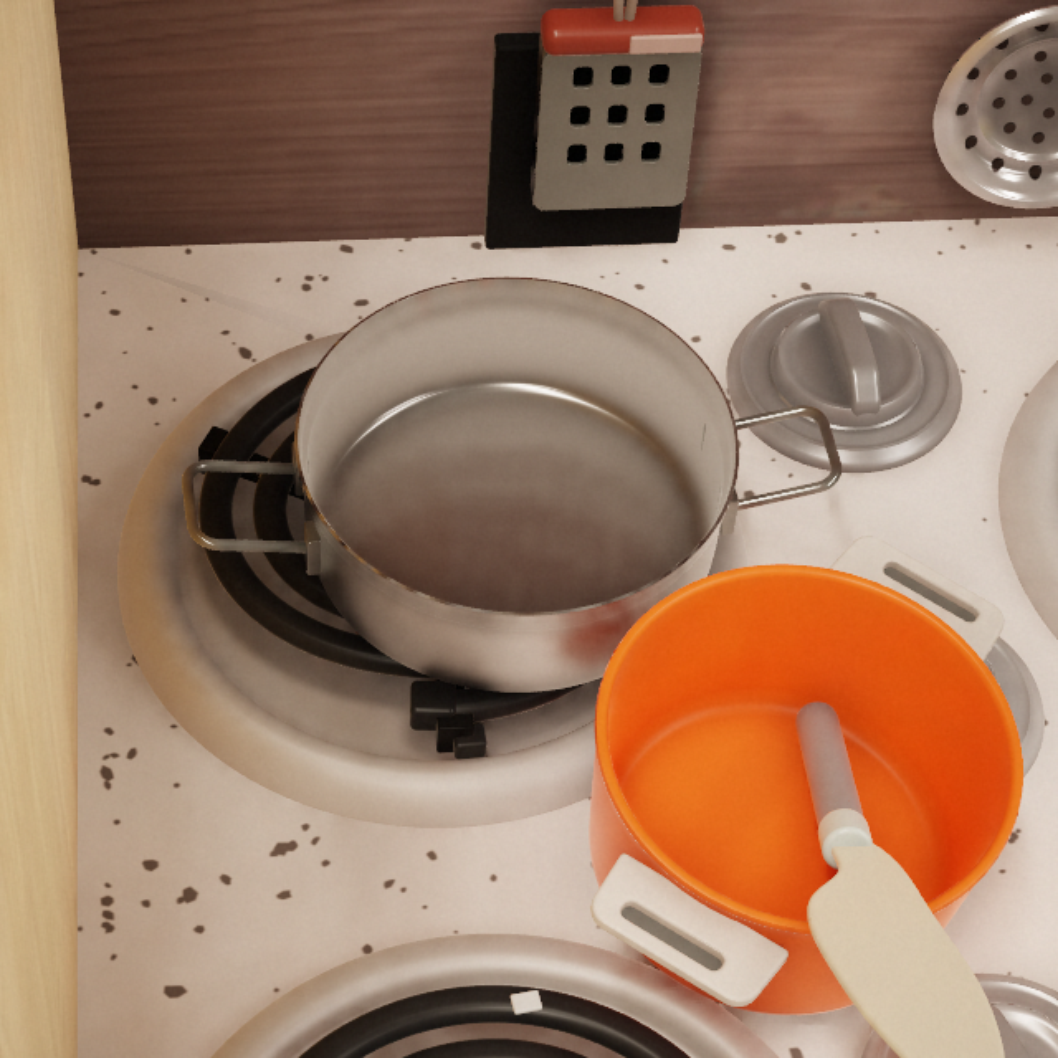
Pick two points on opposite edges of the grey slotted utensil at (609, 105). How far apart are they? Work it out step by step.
True size ≈ 3.7 cm
Edge pixels: (536, 101), (695, 111)
Apparent size = √((695 − 536)² + (111 − 101)²) = 159 px
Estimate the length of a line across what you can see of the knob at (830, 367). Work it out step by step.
True size ≈ 5.5 cm
Edge pixels: (747, 322), (948, 431)
Apparent size = √((948 − 747)² + (431 − 322)²) = 229 px
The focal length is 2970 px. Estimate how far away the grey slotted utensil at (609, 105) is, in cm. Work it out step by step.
Depth = focal length × true size / apparent size = 2970 × 3.7 / 159 = 69.1 cm
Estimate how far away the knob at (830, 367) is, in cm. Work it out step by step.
Depth = focal length × true size / apparent size = 2970 × 5.5 / 229 = 71.3 cm
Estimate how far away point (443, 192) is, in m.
0.718
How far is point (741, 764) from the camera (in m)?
0.622
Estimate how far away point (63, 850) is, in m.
0.570
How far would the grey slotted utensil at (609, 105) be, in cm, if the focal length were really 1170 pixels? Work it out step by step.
Depth = focal length × true size / apparent size = 1170 × 3.7 / 159 = 27.2 cm
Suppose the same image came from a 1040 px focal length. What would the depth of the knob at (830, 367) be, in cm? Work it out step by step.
Depth = focal length × true size / apparent size = 1040 × 5.5 / 229 = 25.0 cm
